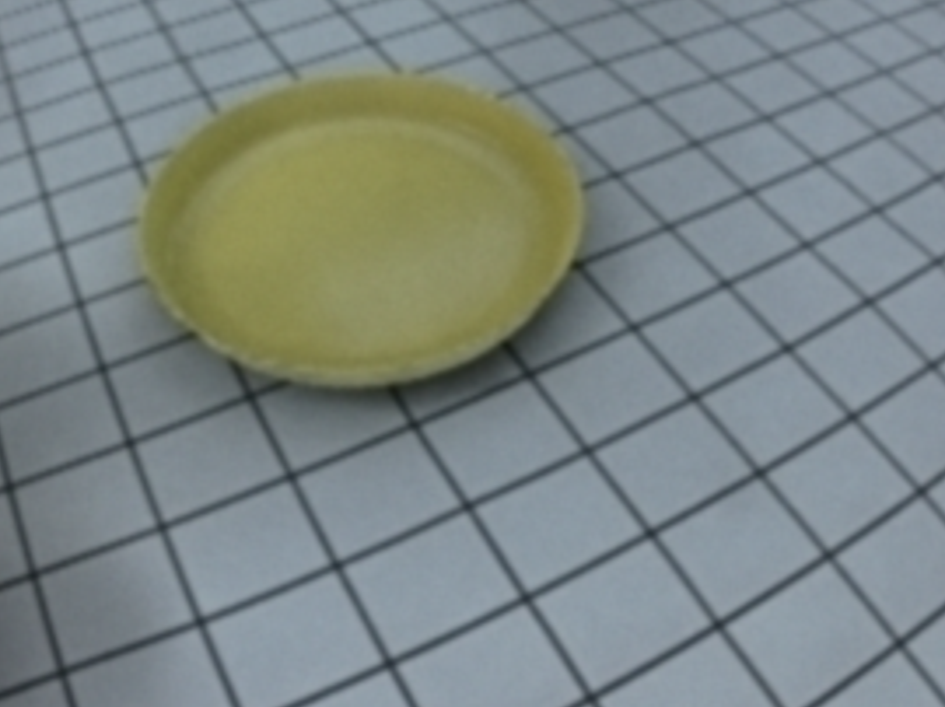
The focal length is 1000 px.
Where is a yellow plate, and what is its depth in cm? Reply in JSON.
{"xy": [292, 278], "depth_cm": 40.5}
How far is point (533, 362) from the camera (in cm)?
36.9
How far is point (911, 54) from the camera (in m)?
0.501
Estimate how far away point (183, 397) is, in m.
0.370
